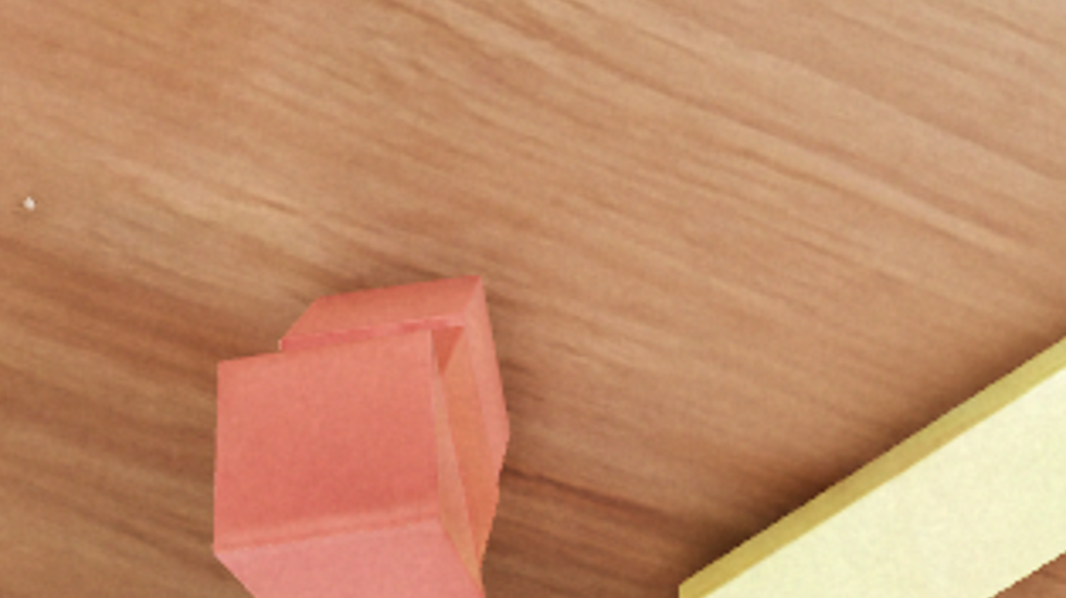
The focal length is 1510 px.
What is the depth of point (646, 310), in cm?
26.5
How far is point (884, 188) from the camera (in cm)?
26.0
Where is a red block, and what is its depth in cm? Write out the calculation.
Pixel: (344, 456)
Opposite edges: (214, 503), (458, 465)
Apparent size = √((458 - 214)² + (503 - 465)²) = 247 px
Physical size ≈ 3.1 cm
Depth = focal length · physical size / apparent size = 1510 · 3.1 / 247 = 19.0 cm
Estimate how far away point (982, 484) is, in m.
0.26
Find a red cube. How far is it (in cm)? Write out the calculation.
Pixel: (470, 402)
Opposite edges: (447, 326), (488, 531)
Apparent size = √((488 - 447)² + (531 - 326)²) = 209 px
Physical size ≈ 3.2 cm
Depth = focal length · physical size / apparent size = 1510 · 3.2 / 209 = 23.1 cm
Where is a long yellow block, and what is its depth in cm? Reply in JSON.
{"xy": [1030, 501], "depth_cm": 26.3}
